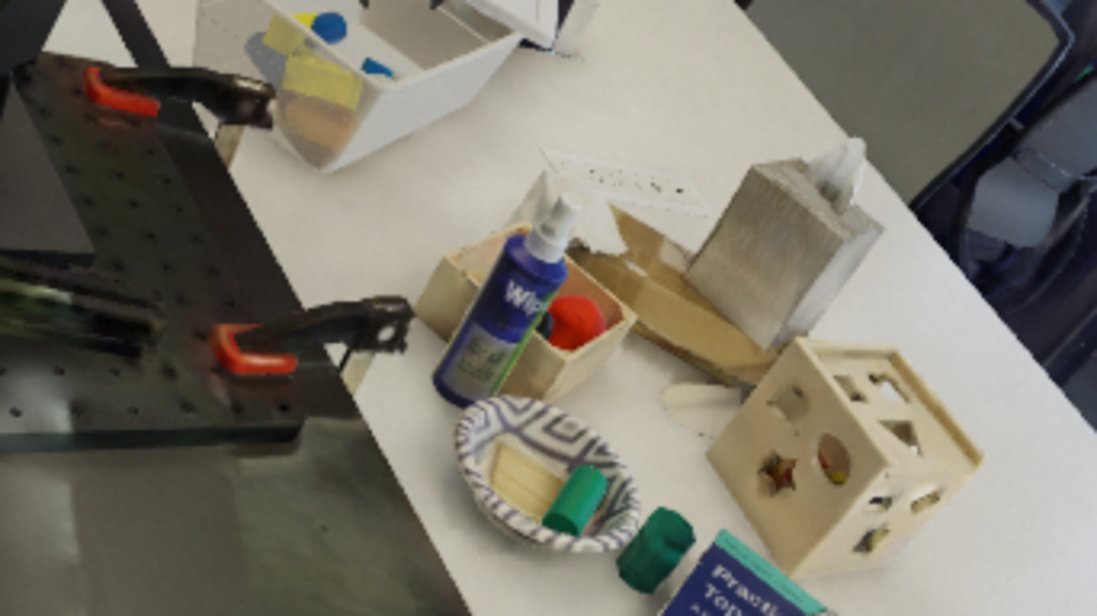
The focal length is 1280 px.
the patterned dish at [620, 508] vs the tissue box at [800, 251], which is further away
tissue box

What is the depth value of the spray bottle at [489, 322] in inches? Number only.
36.8

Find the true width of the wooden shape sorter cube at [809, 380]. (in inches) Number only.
8.0

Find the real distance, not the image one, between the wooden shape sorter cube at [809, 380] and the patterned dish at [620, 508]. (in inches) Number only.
7.8

